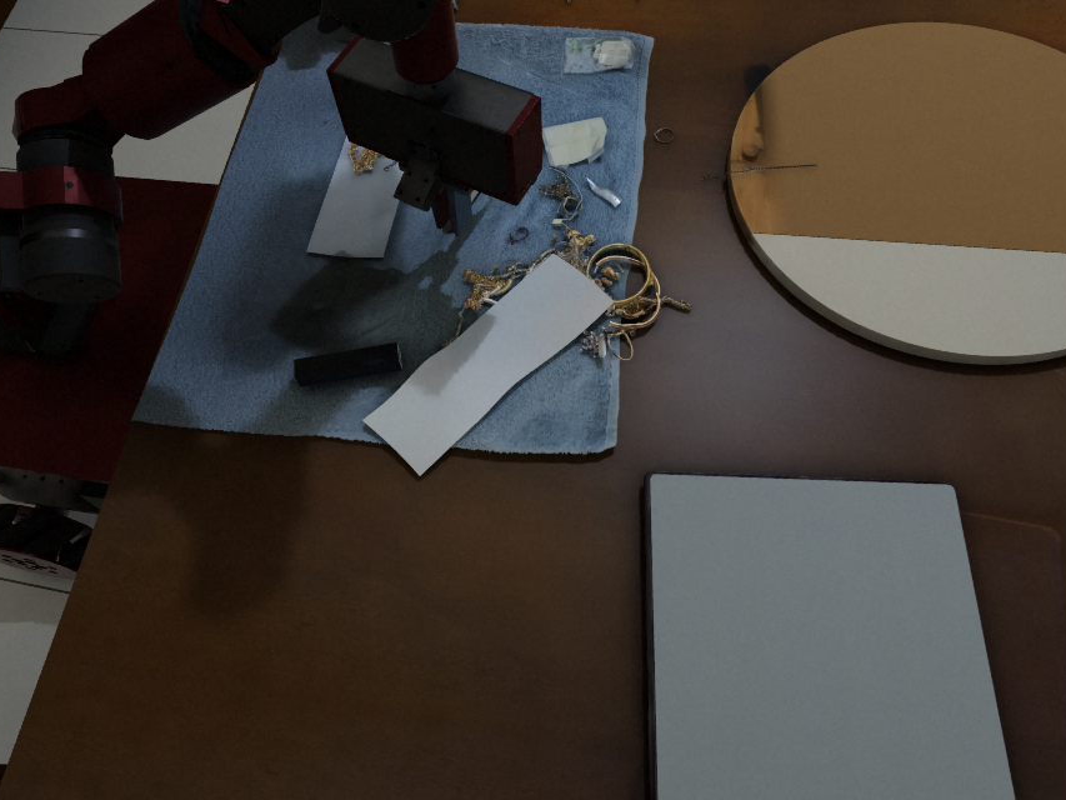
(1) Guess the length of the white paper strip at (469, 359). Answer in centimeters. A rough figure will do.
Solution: around 23 cm
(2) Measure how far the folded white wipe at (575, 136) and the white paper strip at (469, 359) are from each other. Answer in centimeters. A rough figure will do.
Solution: around 27 cm
